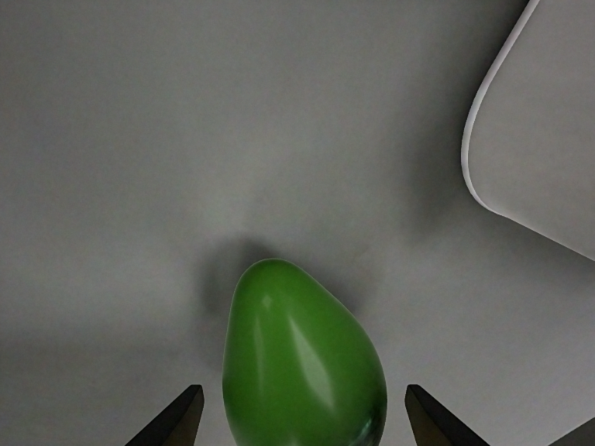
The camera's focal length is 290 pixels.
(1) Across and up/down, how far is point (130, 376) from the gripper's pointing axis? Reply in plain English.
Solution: To line the gripper up with point (130, 376) in its own frame, it should move 79 mm to the left and 14 mm down.
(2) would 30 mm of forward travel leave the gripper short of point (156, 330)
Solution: no
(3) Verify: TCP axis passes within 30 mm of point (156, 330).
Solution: no
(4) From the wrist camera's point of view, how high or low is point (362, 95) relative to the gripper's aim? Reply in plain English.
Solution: Relative to where the jaws point in the wrist view, point (362, 95) is 104 mm up.
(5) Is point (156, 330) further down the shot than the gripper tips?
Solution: No.
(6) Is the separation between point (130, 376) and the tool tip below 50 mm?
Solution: no
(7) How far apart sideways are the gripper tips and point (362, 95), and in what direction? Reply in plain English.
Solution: The arm's lateral step to align the jaws with point (362, 95) is 18 mm to the right.
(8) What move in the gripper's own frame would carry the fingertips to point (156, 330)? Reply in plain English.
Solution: In gripper coordinates, the offset from the fingertips to point (156, 330) is 62 mm to the left, 13 mm up and 17 mm forward.
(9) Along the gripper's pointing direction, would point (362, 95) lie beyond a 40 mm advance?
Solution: no
